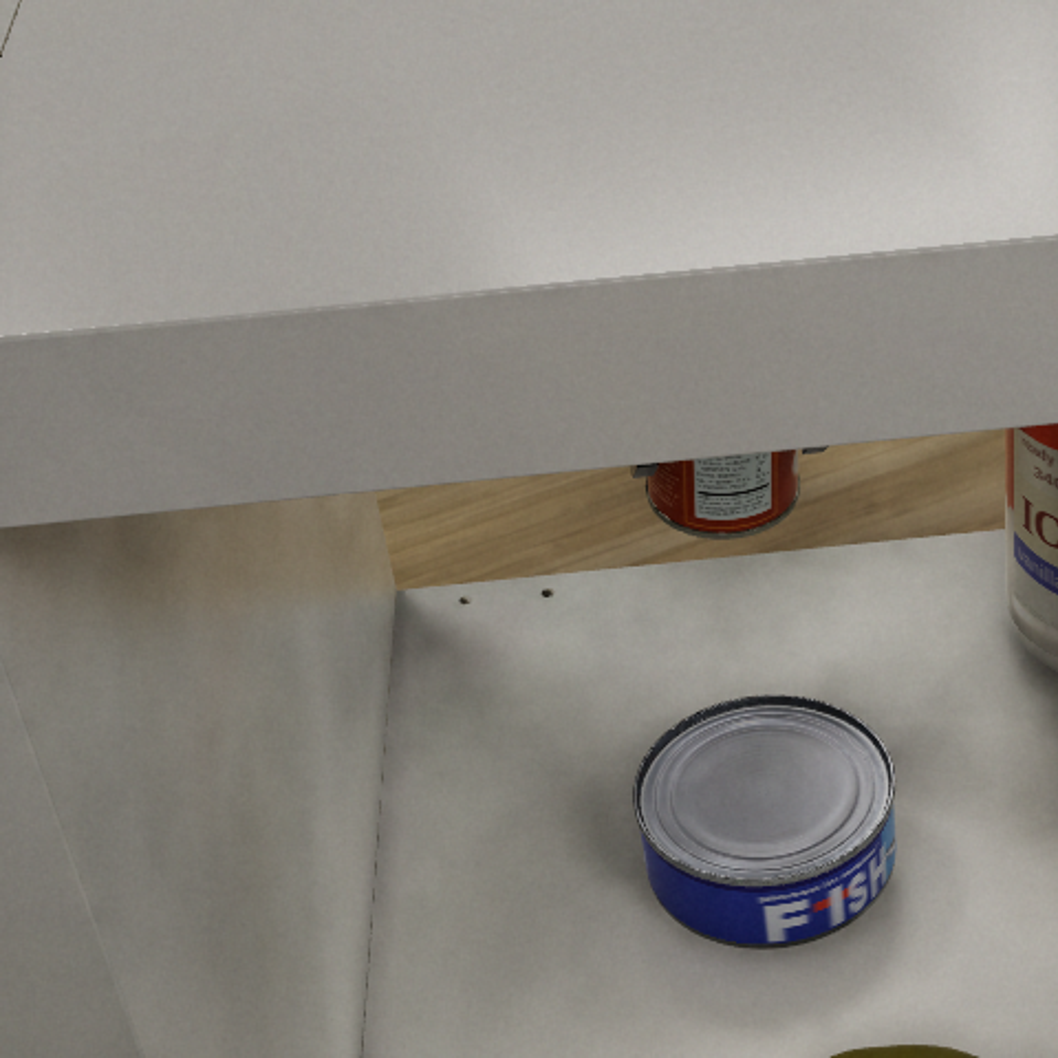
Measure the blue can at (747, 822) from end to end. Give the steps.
Actual size ~ 8.2 cm
Endpoints: (639, 826), (894, 818)
Apparent size = sqrt((894 - 639)**2 + (826 - 818)**2) = 255 px
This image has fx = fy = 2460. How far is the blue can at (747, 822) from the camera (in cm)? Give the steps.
Depth = focal length * actual size / apparent size = 2460 * 8.2 / 255 = 79.1 cm
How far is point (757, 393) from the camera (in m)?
0.422
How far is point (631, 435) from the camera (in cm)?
42.5
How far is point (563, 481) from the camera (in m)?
1.047
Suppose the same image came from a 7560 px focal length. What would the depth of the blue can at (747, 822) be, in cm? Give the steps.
Depth = focal length * actual size / apparent size = 7560 * 8.2 / 255 = 243.1 cm
